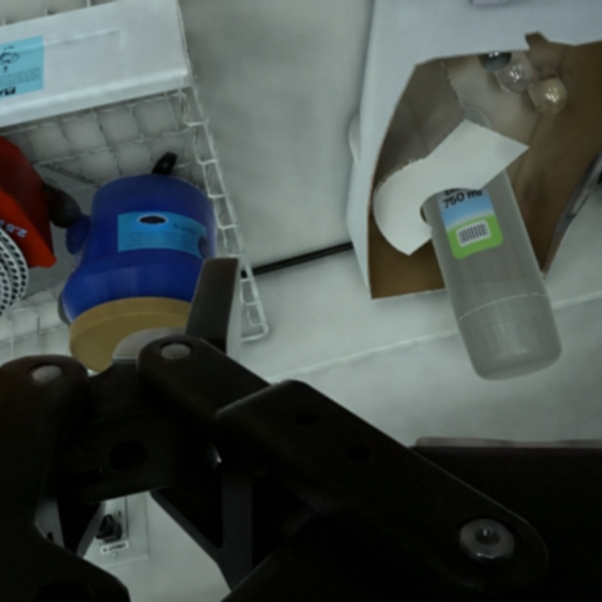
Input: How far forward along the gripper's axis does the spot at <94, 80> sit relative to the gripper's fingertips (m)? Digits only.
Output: 0.387
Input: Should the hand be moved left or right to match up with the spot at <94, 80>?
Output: left
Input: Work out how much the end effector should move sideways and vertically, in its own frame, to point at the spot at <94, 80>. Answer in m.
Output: 0.170 to the left / 0.027 down
